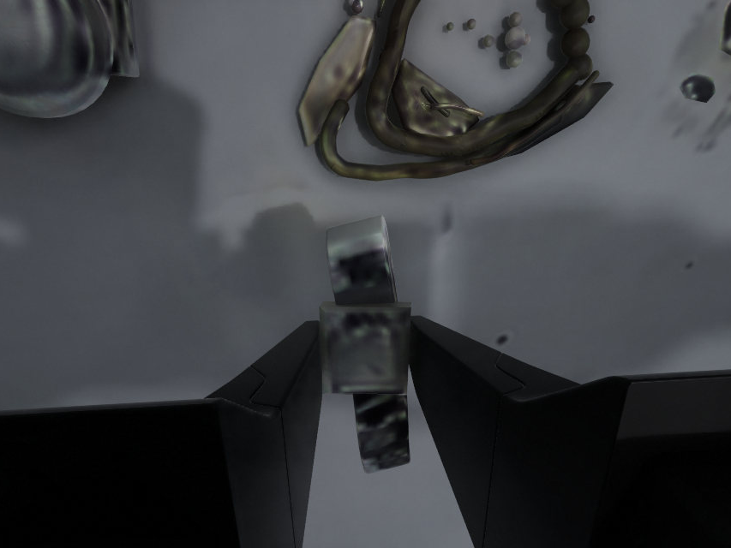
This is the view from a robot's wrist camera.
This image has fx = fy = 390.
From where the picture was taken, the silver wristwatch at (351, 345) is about 10.2 centimetres away.
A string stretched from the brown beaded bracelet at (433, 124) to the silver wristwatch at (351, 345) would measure 8.1 centimetres.
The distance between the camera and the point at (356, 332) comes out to 10.0 centimetres.
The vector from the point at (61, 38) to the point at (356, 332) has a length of 11.2 centimetres.
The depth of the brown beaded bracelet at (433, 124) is 13.3 centimetres.
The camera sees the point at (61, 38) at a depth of 10.1 centimetres.
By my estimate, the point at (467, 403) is 7.3 centimetres from the camera.
